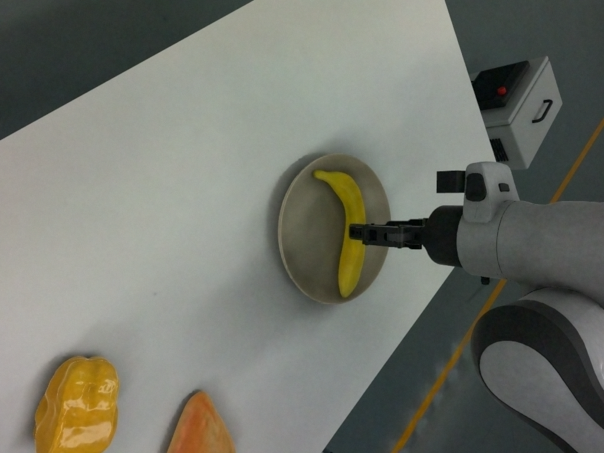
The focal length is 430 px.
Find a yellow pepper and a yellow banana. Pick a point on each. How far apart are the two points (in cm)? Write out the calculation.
Yellow pepper: pixel (72, 412), depth ≈ 40.1 cm
Yellow banana: pixel (355, 259), depth ≈ 64.3 cm
Gap across the image ≈ 32.0 cm
Depth gap = 64.3 − 40.1 = 24.2 cm
Distance = √(gap across the image² + depth gap²) = √(32.0² + 24.2²) = 40.1 cm
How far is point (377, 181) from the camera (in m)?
0.678
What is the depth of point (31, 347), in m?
0.422
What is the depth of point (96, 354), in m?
0.459
